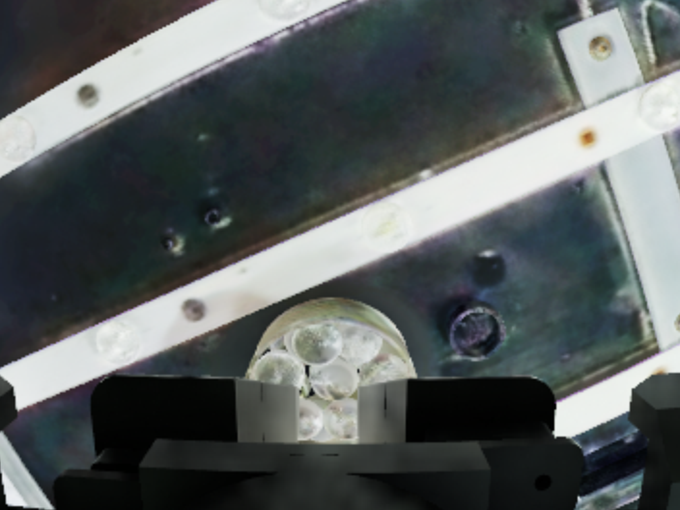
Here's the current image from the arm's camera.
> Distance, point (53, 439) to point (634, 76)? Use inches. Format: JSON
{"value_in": 9.5}
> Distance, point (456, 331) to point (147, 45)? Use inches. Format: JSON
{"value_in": 5.3}
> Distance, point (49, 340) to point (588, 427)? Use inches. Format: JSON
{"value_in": 7.7}
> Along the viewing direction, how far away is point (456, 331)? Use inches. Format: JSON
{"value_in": 8.9}
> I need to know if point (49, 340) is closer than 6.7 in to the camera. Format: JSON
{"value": false}
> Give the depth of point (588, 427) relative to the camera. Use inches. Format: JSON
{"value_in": 9.1}
